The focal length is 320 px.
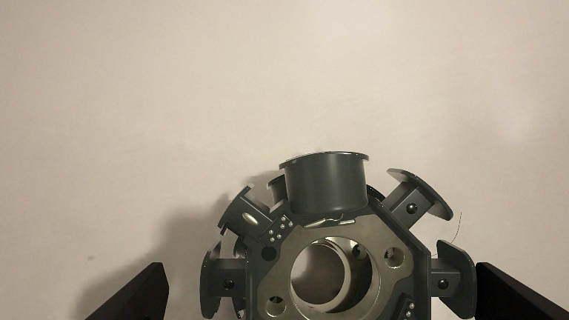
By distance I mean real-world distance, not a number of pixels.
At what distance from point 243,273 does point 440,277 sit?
63mm

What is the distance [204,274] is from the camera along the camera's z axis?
0.317 feet

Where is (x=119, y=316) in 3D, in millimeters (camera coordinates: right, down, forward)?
(-39, 37, 75)

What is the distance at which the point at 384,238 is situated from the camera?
4.06 inches

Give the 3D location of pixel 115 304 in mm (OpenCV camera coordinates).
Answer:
(-41, 35, 78)

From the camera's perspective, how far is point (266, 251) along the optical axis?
102 mm

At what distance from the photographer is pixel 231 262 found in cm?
10.9

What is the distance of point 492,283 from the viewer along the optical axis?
93 mm

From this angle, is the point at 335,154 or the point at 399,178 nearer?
the point at 335,154

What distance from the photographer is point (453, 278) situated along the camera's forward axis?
0.101 metres

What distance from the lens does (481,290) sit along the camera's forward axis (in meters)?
0.098

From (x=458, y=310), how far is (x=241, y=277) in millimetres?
71

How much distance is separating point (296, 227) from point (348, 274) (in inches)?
1.80

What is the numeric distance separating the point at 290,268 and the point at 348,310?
0.092ft

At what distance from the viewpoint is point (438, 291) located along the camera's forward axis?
101 millimetres

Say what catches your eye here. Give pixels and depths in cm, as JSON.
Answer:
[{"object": "dark grey toothed ring", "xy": [396, 290], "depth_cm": 10.2}]
